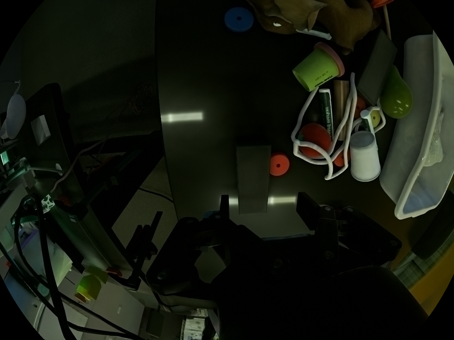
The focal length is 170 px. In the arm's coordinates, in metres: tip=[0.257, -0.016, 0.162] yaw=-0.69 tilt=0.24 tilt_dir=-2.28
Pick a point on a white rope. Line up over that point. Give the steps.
White rope: at (296, 150)
Spot straight below the gripper: (253, 164)
Error right in the picture ~ 0.055 m
Error up in the picture ~ 0.025 m
Picture right, in the arm's axes = (cos(yaw), sin(yaw)) = (cos(-0.69), sin(-0.69)) = (0.771, -0.637)
Picture up, in the arm's axes = (-sin(yaw), cos(yaw)) = (0.637, 0.771)
Move = error right * picture right + error up * picture up = 0.055 * (0.771, -0.637) + 0.025 * (0.637, 0.771) = (0.058, -0.016) m
New position = tip + move = (0.257, -0.016) + (0.058, -0.016) = (0.315, -0.032) m
Length of the move = sqrt(0.058**2 + (-0.016)**2) = 0.060 m
Lined up to begin with (within 0.02 m)? 0.060 >= 0.02, so no
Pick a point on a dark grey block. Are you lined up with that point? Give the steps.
Dark grey block: at (252, 183)
Spot straight below the gripper: (253, 164)
Error right in the picture ~ -0.001 m
Error up in the picture ~ -0.030 m
Picture right, in the arm's axes = (cos(yaw), sin(yaw)) = (cos(-0.69), sin(-0.69)) = (0.771, -0.637)
Picture up, in the arm's axes = (-sin(yaw), cos(yaw)) = (0.637, 0.771)
Move = error right * picture right + error up * picture up = -0.001 * (0.771, -0.637) + (-0.030) * (0.637, 0.771) = (-0.020, -0.022) m
New position = tip + move = (0.257, -0.016) + (-0.020, -0.022) = (0.237, -0.038) m
Length of the move = sqrt((-0.020)**2 + (-0.022)**2) = 0.030 m
Lined up (within 0.02 m)? 0.030 >= 0.02, so no
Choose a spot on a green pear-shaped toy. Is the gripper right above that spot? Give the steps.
Green pear-shaped toy: at (397, 100)
Spot straight below the gripper: (253, 164)
Error right in the picture ~ 0.218 m
Error up in the picture ~ 0.118 m
Picture right, in the arm's axes = (cos(yaw), sin(yaw)) = (cos(-0.69), sin(-0.69)) = (0.771, -0.637)
Picture up, in the arm's axes = (-sin(yaw), cos(yaw)) = (0.637, 0.771)
Move = error right * picture right + error up * picture up = 0.218 * (0.771, -0.637) + 0.118 * (0.637, 0.771) = (0.243, -0.048) m
New position = tip + move = (0.257, -0.016) + (0.243, -0.048) = (0.500, -0.064) m
Length of the move = sqrt(0.243**2 + (-0.048)**2) = 0.248 m
Lined up (within 0.02 m)? 0.248 >= 0.02, so no
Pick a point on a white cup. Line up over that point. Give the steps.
White cup: at (360, 145)
Spot straight below the gripper: (253, 164)
Error right in the picture ~ 0.163 m
Error up in the picture ~ 0.037 m
Picture right, in the arm's axes = (cos(yaw), sin(yaw)) = (cos(-0.69), sin(-0.69)) = (0.771, -0.637)
Picture up, in the arm's axes = (-sin(yaw), cos(yaw)) = (0.637, 0.771)
Move = error right * picture right + error up * picture up = 0.163 * (0.771, -0.637) + 0.037 * (0.637, 0.771) = (0.149, -0.075) m
New position = tip + move = (0.257, -0.016) + (0.149, -0.075) = (0.406, -0.091) m
Length of the move = sqrt(0.149**2 + (-0.075)**2) = 0.167 m
Lined up to begin with (within 0.02 m)? 0.167 >= 0.02, so no
